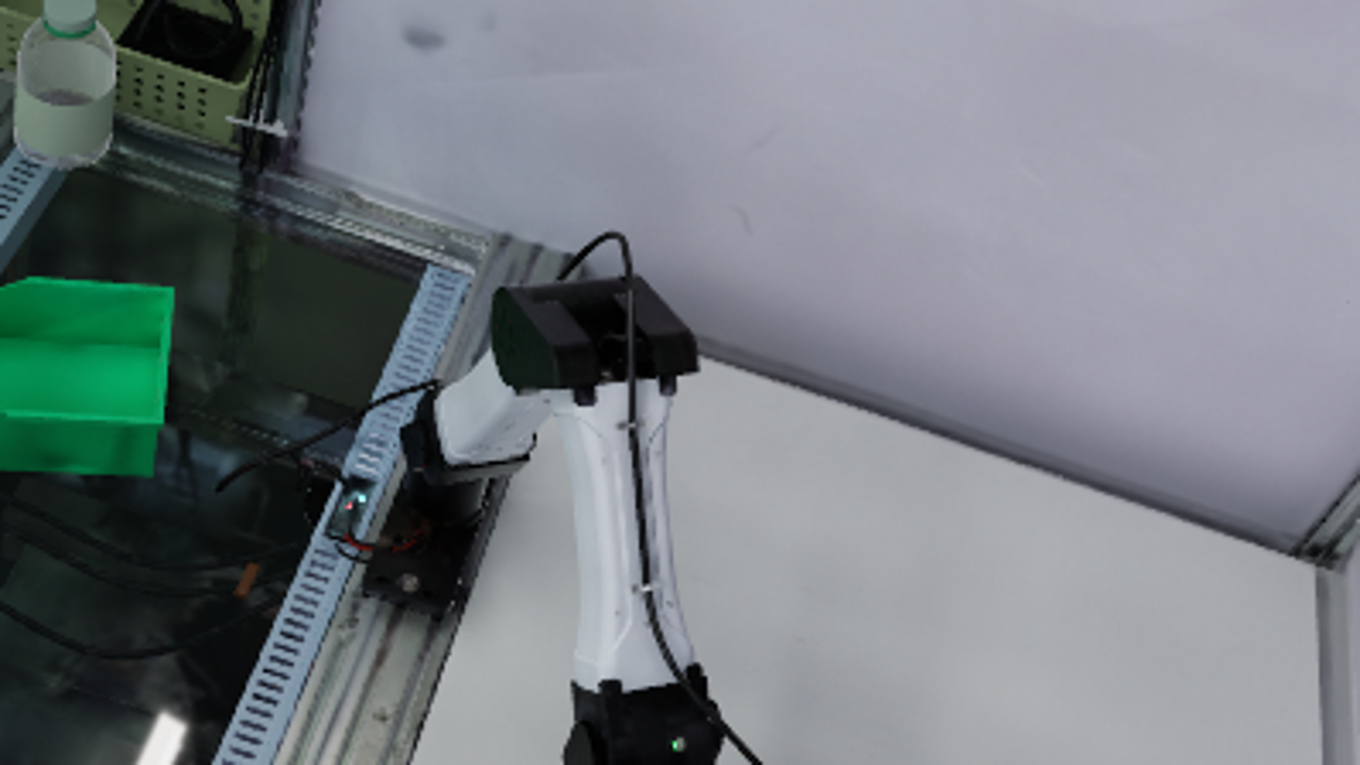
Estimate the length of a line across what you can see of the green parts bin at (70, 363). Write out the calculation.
Real size ≈ 15.0 cm
Edge pixels: (40, 471), (54, 280)
Size in the image = √((54 − 40)² + (471 − 280)²) = 192 px
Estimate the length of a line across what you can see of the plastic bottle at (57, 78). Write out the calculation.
Real size ≈ 8.1 cm
Edge pixels: (17, 78), (116, 78)
Size in the image = 116 − 17 = 99 px
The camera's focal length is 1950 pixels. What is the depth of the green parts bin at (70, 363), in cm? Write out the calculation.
Depth = focal length × real size / size in the image = 1950 × 15.0 / 192 = 152.3 cm
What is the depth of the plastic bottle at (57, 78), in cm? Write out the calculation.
Depth = focal length × real size / size in the image = 1950 × 8.1 / 99 = 159.5 cm
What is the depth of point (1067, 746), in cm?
155.5
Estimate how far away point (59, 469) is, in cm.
149.8
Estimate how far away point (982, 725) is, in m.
1.549
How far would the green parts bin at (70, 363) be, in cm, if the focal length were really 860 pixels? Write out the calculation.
Depth = focal length × real size / size in the image = 860 × 15.0 / 192 = 67.2 cm
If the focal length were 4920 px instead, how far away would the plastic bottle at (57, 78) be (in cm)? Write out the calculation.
Depth = focal length × real size / size in the image = 4920 × 8.1 / 99 = 402.5 cm
